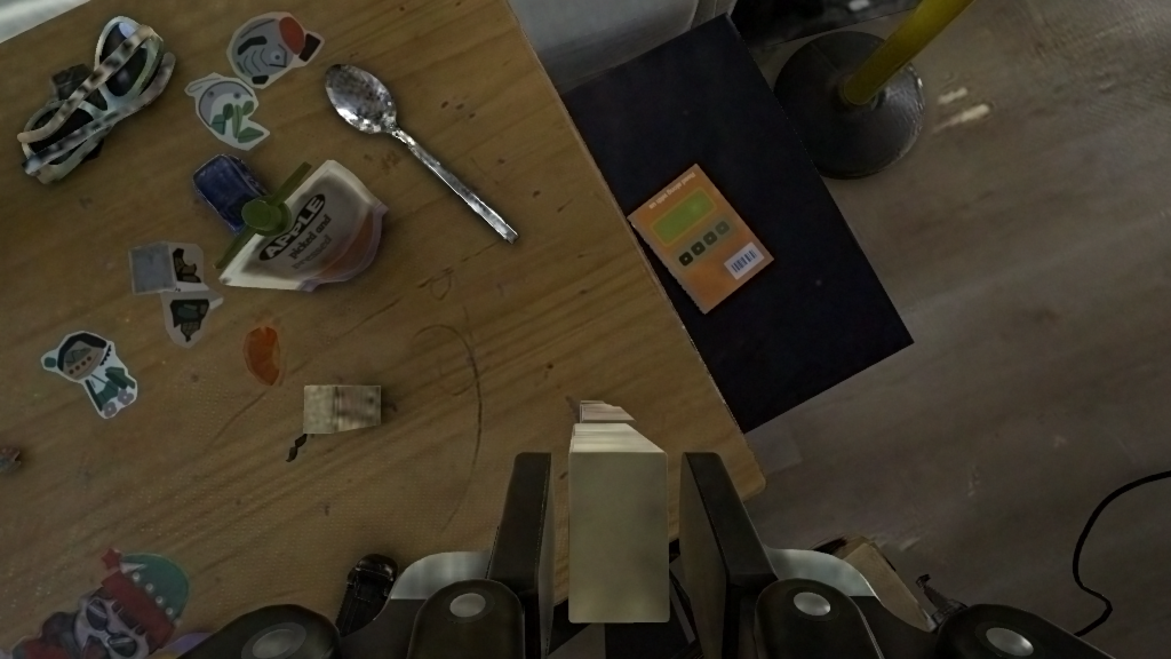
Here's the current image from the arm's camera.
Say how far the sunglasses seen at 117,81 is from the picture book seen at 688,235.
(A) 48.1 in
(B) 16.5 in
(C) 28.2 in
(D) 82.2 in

(C)

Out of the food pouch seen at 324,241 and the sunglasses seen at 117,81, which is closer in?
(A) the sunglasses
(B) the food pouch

(B)

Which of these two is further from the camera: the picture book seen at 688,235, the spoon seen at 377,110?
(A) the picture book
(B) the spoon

(A)

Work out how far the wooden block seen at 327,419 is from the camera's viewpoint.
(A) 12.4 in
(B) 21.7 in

(A)

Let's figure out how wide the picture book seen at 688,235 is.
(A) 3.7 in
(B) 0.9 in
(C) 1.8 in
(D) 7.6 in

(D)

